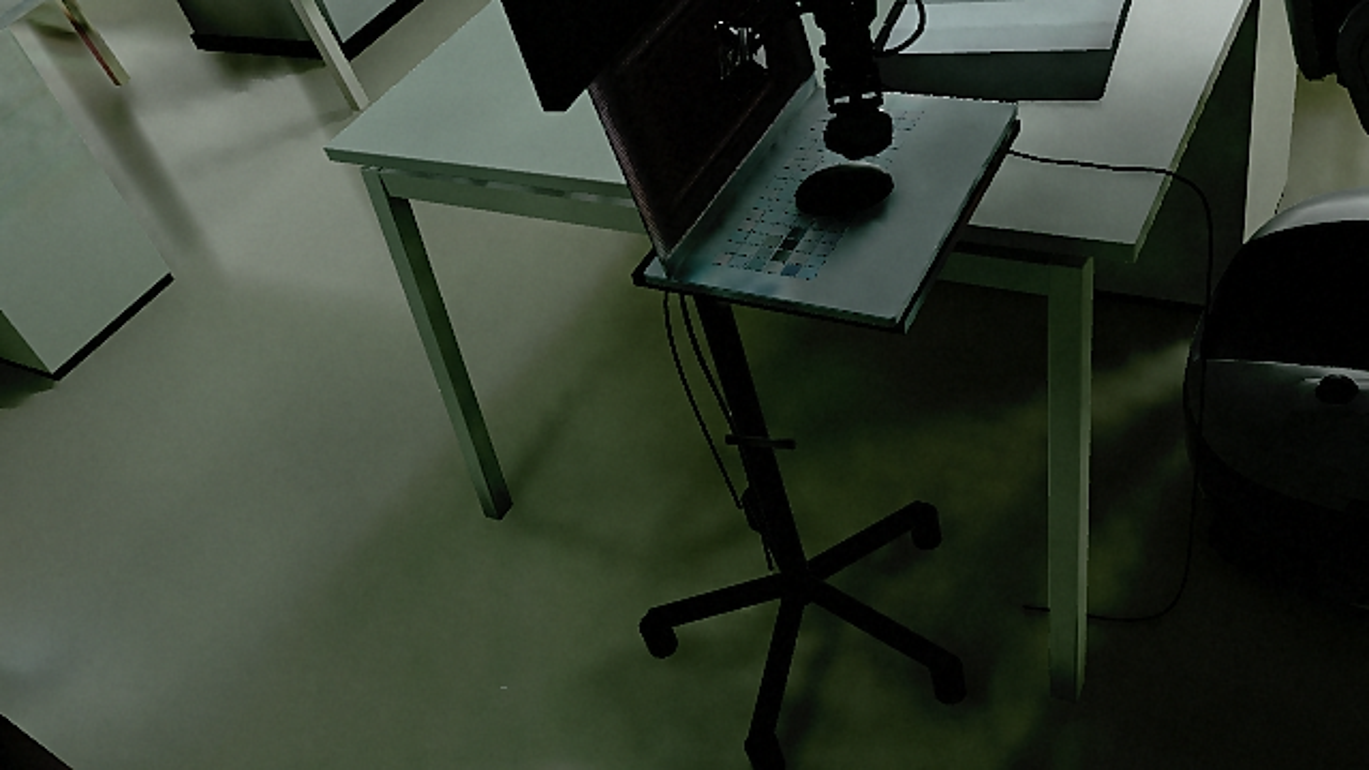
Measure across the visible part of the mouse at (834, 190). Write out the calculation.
Actual span ≈ 9.6 cm
Edges: (795, 200), (891, 176)
Span in pixels = sqrt((891 - 795)^2 + (200 - 176)^2) = 99 px
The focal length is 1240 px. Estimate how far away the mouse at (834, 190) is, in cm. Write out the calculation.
Depth = focal length * actual span / span in pixels = 1240 * 9.6 / 99 = 120.2 cm
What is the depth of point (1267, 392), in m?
1.597
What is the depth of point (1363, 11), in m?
1.289
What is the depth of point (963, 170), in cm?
123.0
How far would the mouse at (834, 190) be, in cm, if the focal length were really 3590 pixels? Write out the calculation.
Depth = focal length * actual span / span in pixels = 3590 * 9.6 / 99 = 348.1 cm
